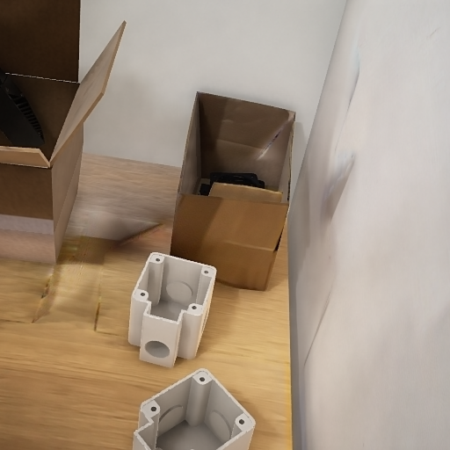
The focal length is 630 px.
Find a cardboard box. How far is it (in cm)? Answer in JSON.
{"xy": [219, 123], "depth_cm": 65.4}
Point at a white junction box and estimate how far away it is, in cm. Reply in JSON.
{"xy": [162, 312], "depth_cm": 53.6}
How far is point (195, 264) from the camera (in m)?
0.51
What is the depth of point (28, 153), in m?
0.40
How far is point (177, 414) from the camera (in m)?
0.44
